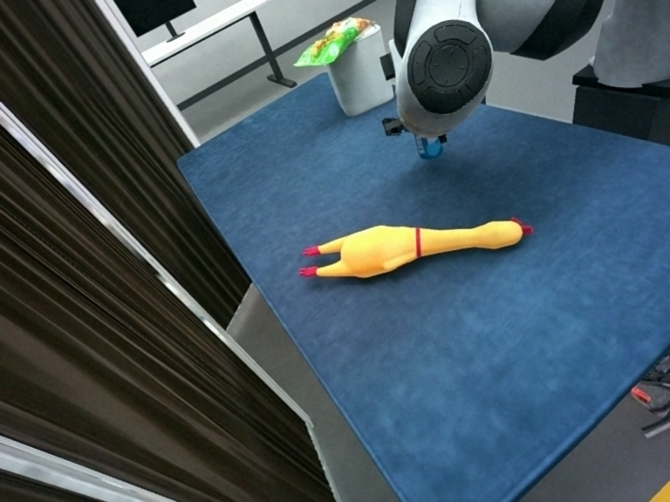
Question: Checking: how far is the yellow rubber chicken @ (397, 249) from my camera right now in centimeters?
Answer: Roughly 50.4 cm from the viewpoint.

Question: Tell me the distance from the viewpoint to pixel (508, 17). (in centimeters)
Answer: I'd estimate 32.9 cm.

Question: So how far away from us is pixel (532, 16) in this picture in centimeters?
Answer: It's roughly 32.5 cm from the lens.

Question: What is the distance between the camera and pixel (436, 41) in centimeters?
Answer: That's 30.3 cm.

